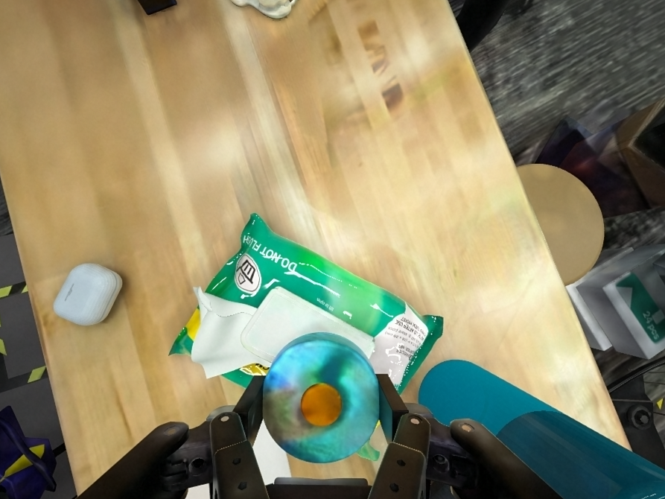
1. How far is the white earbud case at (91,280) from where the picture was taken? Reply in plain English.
Its depth is about 239 millimetres.
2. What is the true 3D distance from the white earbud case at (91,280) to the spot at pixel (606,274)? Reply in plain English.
Around 1746 millimetres.
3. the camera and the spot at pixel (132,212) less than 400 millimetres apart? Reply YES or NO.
YES
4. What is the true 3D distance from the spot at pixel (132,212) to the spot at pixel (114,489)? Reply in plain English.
That's roughly 298 millimetres.
